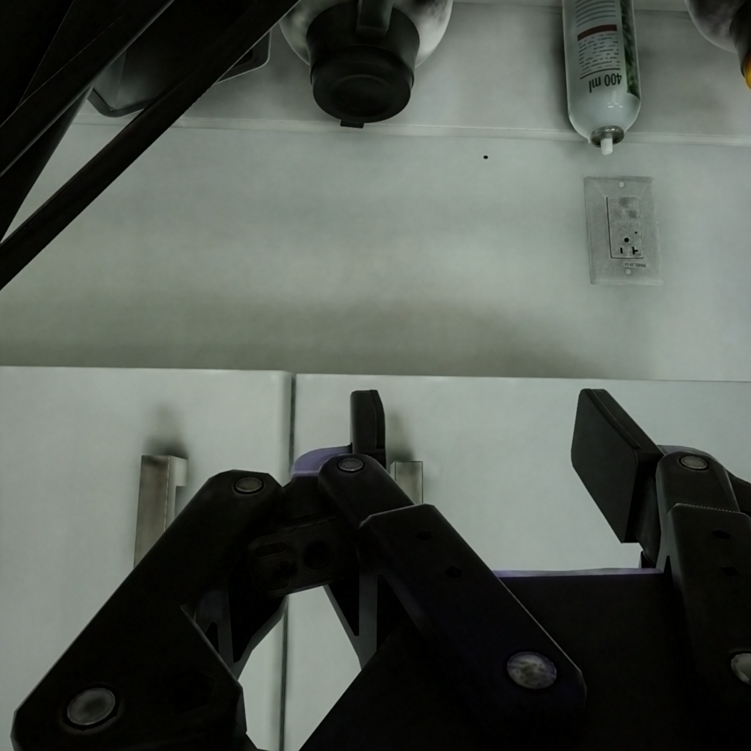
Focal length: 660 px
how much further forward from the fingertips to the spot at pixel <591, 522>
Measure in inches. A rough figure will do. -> 4
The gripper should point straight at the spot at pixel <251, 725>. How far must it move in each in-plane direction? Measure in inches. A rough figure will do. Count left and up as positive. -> (3, -7)
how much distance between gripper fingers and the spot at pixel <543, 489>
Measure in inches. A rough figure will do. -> 6
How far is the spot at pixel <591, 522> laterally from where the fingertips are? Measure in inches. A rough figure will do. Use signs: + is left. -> -3
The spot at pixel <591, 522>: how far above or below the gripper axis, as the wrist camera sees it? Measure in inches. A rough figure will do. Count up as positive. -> -4
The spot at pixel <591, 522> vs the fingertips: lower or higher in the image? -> lower
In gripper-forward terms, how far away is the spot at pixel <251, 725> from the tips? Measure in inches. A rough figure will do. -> 2
